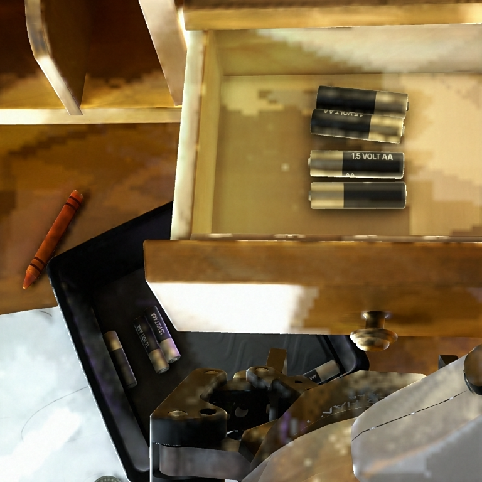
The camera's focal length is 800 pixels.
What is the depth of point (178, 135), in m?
0.655
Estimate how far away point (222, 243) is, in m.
0.355
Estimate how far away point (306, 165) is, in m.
0.435
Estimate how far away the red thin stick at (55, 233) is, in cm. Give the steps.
Real size ≈ 8.7 cm
Edge pixels: (24, 288), (79, 192)
Apparent size = sqrt((79 - 24)^2 + (288 - 192)^2) = 111 px
Distance from the camera = focal length * real size / apparent size = 800 * 8.7 / 111 = 62.7 cm
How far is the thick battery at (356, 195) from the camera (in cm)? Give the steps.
Real size ≈ 5.0 cm
Edge pixels: (308, 195), (406, 195)
Apparent size = 406 - 308 = 98 px
Distance from the camera = focal length * real size / apparent size = 800 * 5.0 / 98 = 40.8 cm
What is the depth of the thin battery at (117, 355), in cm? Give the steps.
Real size ≈ 4.4 cm
Edge pixels: (107, 331), (131, 388)
Apparent size = sqrt((131 - 107)^2 + (388 - 331)^2) = 62 px
Distance from the camera = focal length * real size / apparent size = 800 * 4.4 / 62 = 56.8 cm
